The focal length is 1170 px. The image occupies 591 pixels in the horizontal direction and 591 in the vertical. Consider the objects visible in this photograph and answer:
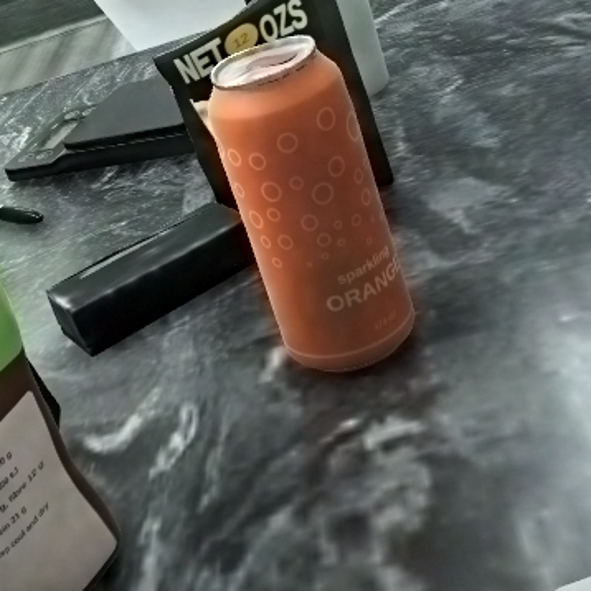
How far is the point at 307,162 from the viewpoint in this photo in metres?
0.52

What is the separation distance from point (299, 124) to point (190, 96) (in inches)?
8.30

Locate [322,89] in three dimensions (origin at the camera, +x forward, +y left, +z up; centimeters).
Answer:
(51.5, -1.2, 9.1)

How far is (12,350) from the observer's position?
425 millimetres

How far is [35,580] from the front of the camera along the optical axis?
1.515 feet

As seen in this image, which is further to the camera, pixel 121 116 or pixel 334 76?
pixel 121 116

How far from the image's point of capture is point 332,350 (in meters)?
0.57

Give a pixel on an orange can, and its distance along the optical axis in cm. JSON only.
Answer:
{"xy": [296, 151], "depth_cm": 51.7}

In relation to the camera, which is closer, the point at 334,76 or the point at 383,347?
the point at 334,76

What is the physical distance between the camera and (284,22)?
698mm

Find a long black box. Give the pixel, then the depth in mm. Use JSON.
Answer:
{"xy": [114, 289], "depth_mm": 665}

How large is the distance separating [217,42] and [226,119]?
191 mm

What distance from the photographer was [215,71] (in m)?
0.54

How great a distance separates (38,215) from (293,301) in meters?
0.36

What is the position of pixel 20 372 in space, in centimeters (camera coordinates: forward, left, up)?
(43.2, 10.2, -2.9)

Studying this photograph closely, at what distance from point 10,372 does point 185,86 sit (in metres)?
0.32

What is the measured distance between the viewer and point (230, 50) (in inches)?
27.56

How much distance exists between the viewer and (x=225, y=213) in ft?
2.35

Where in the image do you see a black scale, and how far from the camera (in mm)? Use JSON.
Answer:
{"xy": [86, 139], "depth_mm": 928}
